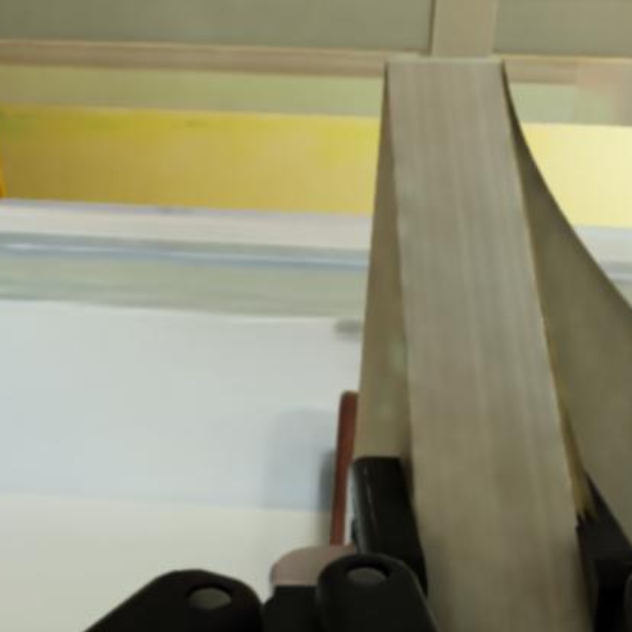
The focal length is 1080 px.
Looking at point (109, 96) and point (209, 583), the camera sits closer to point (209, 583).
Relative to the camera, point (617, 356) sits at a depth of 7.1 inches.
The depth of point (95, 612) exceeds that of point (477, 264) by 16.9 inches.
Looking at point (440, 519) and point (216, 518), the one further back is point (216, 518).
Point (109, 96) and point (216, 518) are 45.7 inches apart.
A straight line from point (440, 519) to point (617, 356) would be 2.1 inches long.
